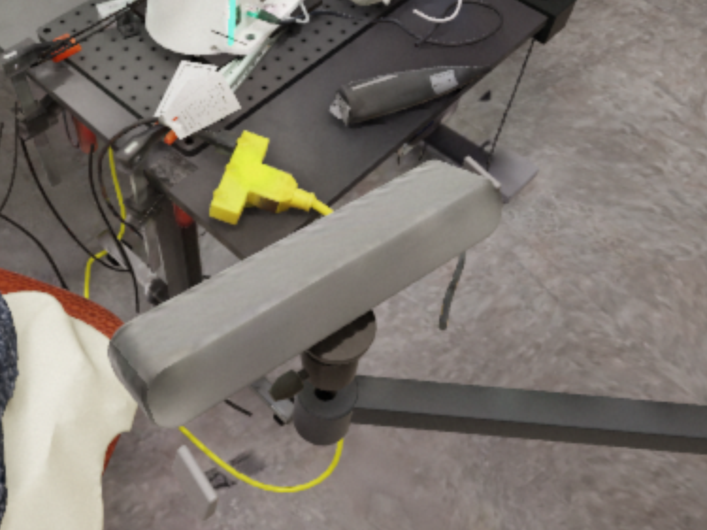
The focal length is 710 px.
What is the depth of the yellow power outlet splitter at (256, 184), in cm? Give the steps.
True size: about 9.9 cm
Opposite edges: (226, 171), (308, 208)
Size in pixels = sqrt((308 - 226)^2 + (208 - 171)^2) = 90 px
Depth = focal length * true size / size in pixels = 710 * 9.9 / 90 = 78.1 cm
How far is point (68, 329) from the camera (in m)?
0.924
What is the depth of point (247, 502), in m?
1.340
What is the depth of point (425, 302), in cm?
160.2
